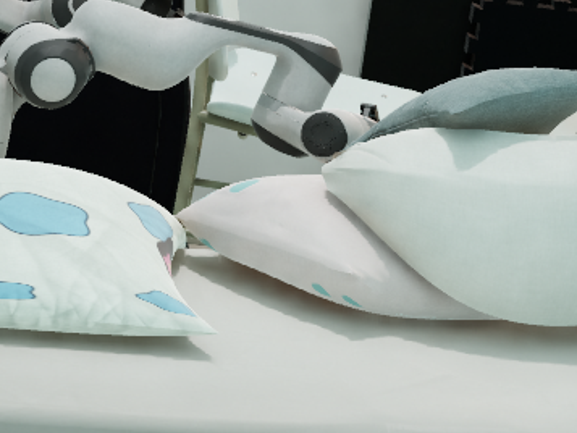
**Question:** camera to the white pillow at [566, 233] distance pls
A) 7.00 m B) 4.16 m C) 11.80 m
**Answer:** B

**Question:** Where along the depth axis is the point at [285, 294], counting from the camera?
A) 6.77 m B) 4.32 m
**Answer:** B

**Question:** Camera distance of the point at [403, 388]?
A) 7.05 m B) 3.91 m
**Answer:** B

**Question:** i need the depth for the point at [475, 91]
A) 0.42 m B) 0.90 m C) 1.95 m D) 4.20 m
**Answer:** D

